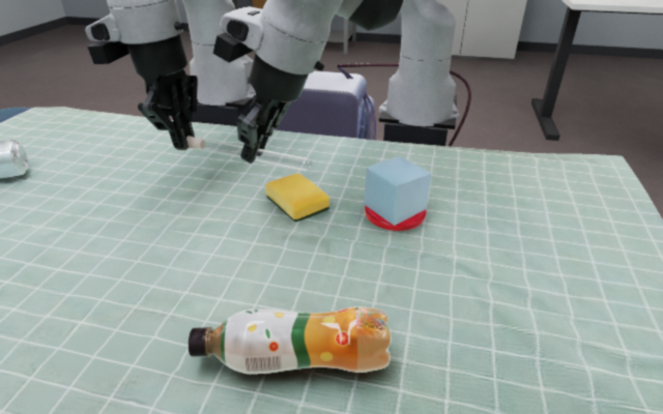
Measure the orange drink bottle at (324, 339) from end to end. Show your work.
Actual span ~ 19.0 cm
Edges: (205, 341), (391, 339)
Span in the image = sqrt((391 - 205)**2 + (341 - 339)**2) = 186 px
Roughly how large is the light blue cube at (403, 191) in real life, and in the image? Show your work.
Actual span ~ 9.8 cm
Edges: (364, 186), (427, 195)
Span in the image = sqrt((427 - 364)**2 + (195 - 186)**2) = 64 px
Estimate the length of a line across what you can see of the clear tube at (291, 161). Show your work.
Actual span ~ 8.8 cm
Edges: (256, 154), (311, 165)
Span in the image = sqrt((311 - 256)**2 + (165 - 154)**2) = 56 px
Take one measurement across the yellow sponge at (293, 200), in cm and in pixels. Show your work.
Actual span ~ 7.1 cm
Edges: (283, 212), (311, 181)
Span in the image = sqrt((311 - 283)**2 + (212 - 181)**2) = 42 px
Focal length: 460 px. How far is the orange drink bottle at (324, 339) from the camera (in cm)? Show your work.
Depth = focal length * actual span / span in the image = 460 * 19.0 / 186 = 47.0 cm
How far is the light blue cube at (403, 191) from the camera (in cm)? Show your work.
Depth = focal length * actual span / span in the image = 460 * 9.8 / 64 = 70.4 cm
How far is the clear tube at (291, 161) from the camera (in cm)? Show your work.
Depth = focal length * actual span / span in the image = 460 * 8.8 / 56 = 72.3 cm
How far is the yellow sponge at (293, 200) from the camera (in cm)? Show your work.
Depth = focal length * actual span / span in the image = 460 * 7.1 / 42 = 77.8 cm
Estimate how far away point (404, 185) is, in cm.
66.9
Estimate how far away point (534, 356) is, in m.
0.513
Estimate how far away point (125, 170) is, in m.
0.861
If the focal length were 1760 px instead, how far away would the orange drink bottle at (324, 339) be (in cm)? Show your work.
Depth = focal length * actual span / span in the image = 1760 * 19.0 / 186 = 179.8 cm
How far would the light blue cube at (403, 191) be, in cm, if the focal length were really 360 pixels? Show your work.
Depth = focal length * actual span / span in the image = 360 * 9.8 / 64 = 55.1 cm
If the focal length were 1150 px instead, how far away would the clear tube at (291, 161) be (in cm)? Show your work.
Depth = focal length * actual span / span in the image = 1150 * 8.8 / 56 = 180.7 cm
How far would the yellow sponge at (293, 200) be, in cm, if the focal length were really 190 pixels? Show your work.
Depth = focal length * actual span / span in the image = 190 * 7.1 / 42 = 32.1 cm
